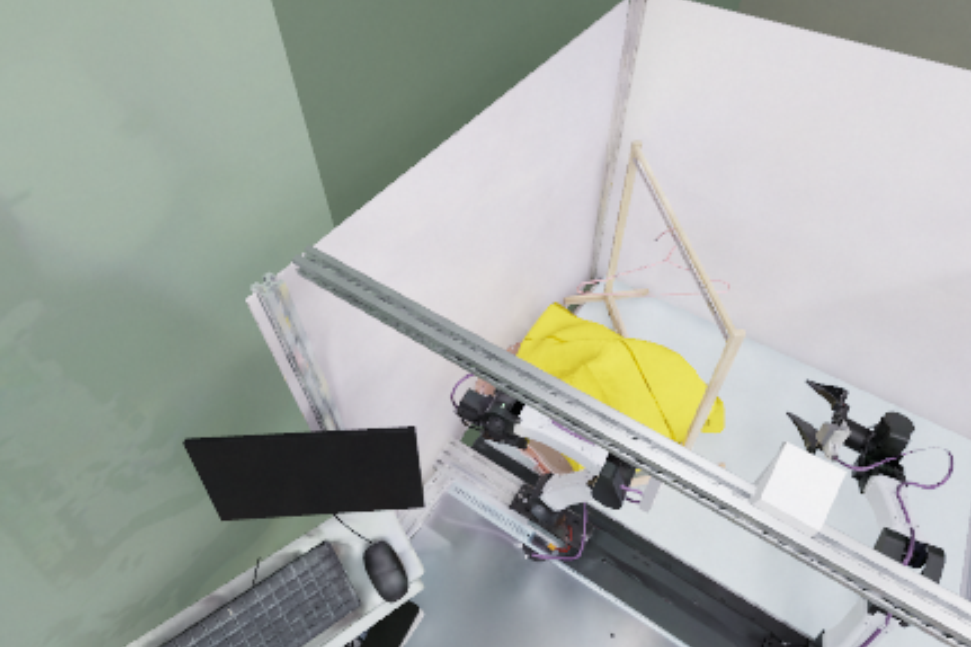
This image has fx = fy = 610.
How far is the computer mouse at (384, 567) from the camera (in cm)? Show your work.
True size ≈ 10.4 cm
Edge pixels: (372, 543), (400, 599)
Size in pixels = √((400 − 372)² + (599 − 543)²) = 63 px
Depth = focal length × true size / size in pixels = 610 × 10.4 / 63 = 100.7 cm
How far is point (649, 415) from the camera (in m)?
1.462
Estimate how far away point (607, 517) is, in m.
1.508
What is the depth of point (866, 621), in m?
1.062
